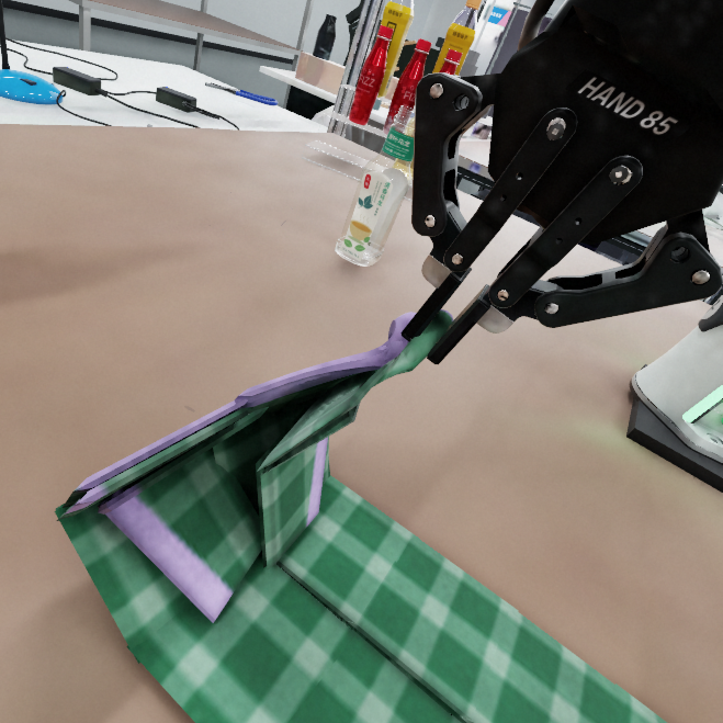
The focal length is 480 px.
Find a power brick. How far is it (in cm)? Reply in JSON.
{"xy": [80, 83], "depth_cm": 103.9}
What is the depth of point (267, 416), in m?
0.282
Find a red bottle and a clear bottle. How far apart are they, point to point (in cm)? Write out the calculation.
Red bottle: pixel (369, 72), depth ≈ 103.9 cm
Clear bottle: pixel (385, 204), depth ≈ 62.7 cm
Difference across the image ≈ 43.4 cm
Depth difference = 103.9 − 62.7 = 41.2 cm
Straight-line distance = √(difference across the image² + depth difference²) = √(43.4² + 41.2²) = 59.8 cm
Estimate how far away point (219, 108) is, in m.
1.328
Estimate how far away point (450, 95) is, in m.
0.176
